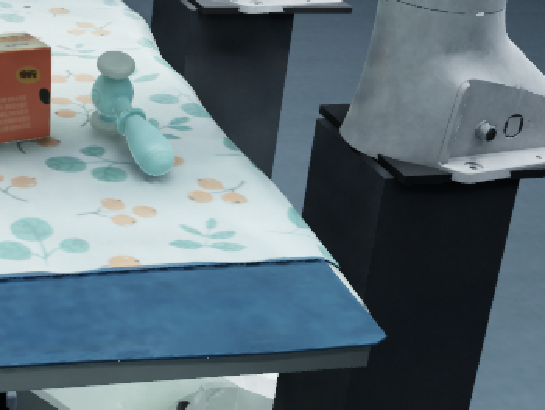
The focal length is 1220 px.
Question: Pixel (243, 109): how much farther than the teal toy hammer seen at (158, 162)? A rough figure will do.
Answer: Estimated 58 centimetres.

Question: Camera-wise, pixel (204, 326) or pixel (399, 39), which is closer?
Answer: That's pixel (204, 326).

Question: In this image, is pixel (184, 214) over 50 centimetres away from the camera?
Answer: yes

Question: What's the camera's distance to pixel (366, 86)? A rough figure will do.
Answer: That's 111 centimetres.

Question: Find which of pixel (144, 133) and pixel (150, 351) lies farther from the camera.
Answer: Pixel (144, 133).

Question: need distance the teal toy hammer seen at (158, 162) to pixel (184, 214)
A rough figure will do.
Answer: It comes to 6 centimetres.

